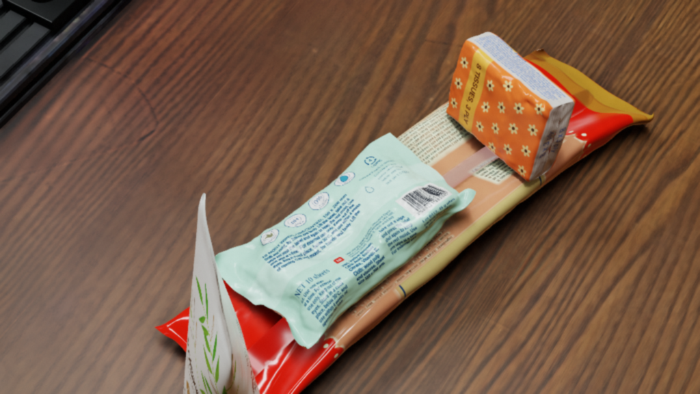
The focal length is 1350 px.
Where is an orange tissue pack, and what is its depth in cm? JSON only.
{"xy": [499, 92], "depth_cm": 73.2}
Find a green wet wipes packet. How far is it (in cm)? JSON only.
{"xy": [409, 208], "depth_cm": 70.5}
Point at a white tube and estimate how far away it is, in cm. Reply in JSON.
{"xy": [204, 371], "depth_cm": 53.2}
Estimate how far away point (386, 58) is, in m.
0.852
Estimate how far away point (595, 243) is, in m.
0.765
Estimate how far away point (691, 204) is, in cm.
78.1
